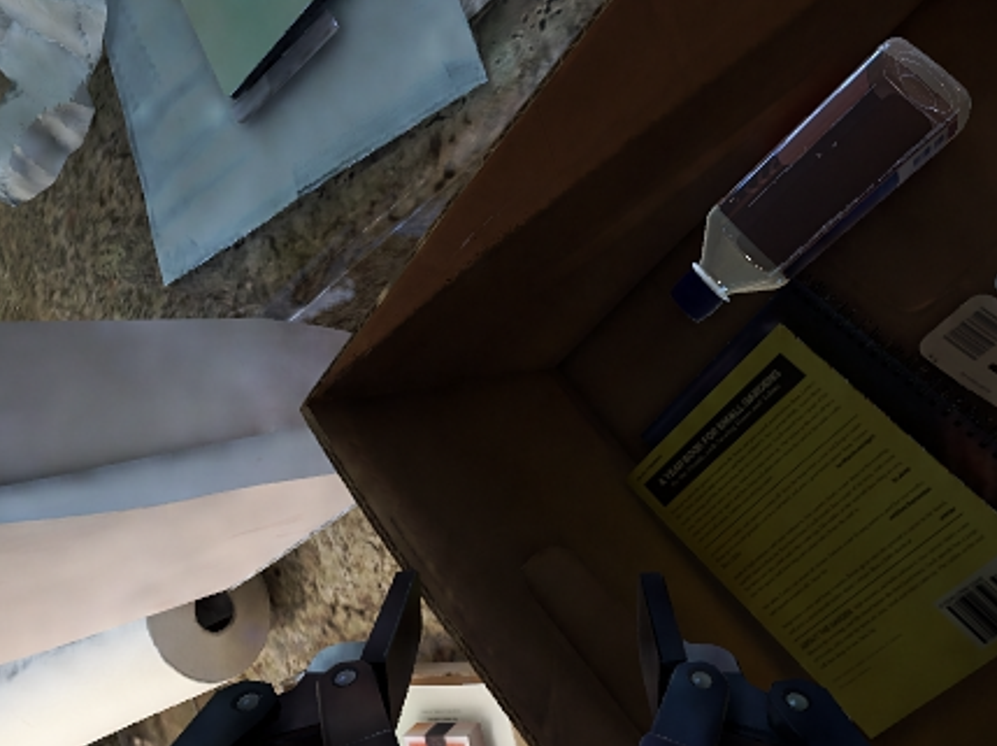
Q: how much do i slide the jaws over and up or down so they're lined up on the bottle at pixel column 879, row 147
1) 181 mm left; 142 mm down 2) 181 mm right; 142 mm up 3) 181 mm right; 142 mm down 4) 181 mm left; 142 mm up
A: 2)
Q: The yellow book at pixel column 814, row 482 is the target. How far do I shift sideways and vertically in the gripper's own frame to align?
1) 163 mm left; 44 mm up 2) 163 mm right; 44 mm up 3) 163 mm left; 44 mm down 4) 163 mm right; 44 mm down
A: 4)
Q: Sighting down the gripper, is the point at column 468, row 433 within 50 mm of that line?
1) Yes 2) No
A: 1)
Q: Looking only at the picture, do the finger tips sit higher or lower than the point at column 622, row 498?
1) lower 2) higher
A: 1)
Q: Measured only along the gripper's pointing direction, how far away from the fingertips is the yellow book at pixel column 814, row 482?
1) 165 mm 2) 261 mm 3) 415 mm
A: 1)
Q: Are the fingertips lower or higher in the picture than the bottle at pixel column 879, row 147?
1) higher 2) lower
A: 2)
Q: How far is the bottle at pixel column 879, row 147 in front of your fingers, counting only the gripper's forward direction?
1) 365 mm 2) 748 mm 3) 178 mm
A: 3)
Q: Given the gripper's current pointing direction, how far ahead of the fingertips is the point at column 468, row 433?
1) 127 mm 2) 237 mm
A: 1)
